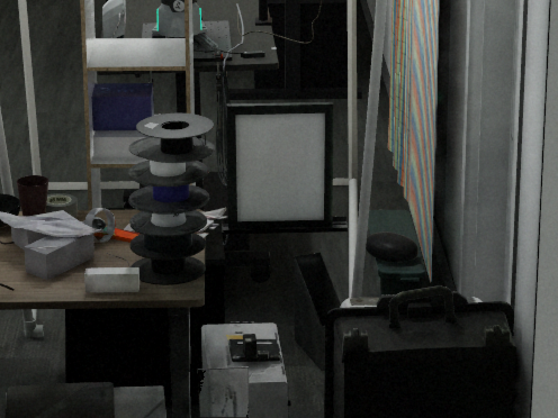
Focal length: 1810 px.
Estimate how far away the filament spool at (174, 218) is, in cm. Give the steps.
Physical size ≈ 20.0 cm
Edges: (132, 216), (206, 221)
Size in pixels = sqrt((206 - 132)^2 + (221 - 216)^2) = 74 px
Distance from the camera = focal length * physical size / size in pixels = 1810 * 20.0 / 74 = 489.2 cm
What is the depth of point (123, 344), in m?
5.542
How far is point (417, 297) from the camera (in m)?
4.757
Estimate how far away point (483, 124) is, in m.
5.733
